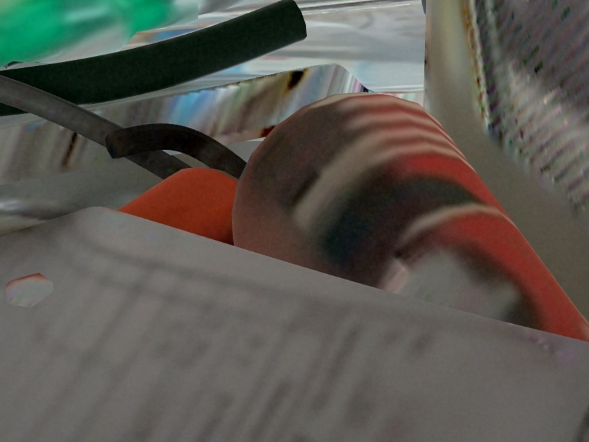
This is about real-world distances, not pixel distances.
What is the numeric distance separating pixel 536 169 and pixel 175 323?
8.0 centimetres

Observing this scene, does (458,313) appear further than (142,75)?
No

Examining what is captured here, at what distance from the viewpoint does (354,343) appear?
189 mm

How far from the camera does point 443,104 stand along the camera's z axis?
0.273m

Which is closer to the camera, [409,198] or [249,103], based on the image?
[409,198]

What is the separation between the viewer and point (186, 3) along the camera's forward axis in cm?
30.2

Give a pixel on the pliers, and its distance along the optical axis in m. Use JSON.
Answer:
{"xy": [83, 83], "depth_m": 0.283}

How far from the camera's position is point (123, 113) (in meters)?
0.285

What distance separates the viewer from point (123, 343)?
0.661ft

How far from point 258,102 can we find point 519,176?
68 millimetres

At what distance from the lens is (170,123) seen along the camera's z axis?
0.927 feet

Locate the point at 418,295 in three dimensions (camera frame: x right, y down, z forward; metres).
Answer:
(0.021, 0.013, 0.203)

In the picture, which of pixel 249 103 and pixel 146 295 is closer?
pixel 146 295

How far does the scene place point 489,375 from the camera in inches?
6.97

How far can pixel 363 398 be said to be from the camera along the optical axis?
181 millimetres

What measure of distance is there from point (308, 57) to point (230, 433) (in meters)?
0.179

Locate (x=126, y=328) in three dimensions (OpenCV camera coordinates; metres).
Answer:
(-0.029, 0.018, 0.204)

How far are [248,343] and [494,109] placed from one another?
0.084 m
